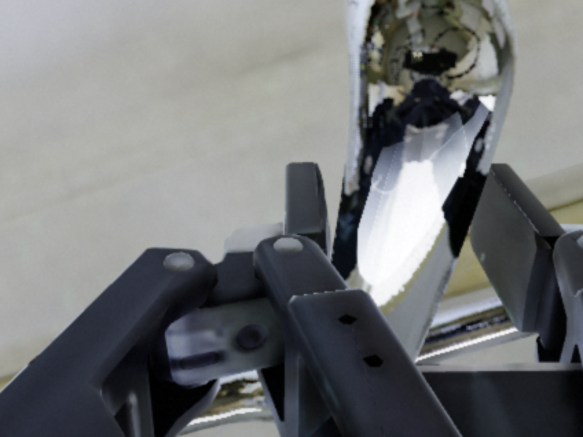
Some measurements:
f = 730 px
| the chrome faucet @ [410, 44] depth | 11.3 centimeters |
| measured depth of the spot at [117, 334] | 10.2 centimeters |
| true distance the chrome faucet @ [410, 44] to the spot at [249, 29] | 39.3 centimeters |
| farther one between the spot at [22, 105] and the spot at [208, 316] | The spot at [22, 105] |
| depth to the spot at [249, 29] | 49.0 centimeters |
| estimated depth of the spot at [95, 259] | 46.6 centimeters |
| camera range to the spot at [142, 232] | 46.7 centimeters |
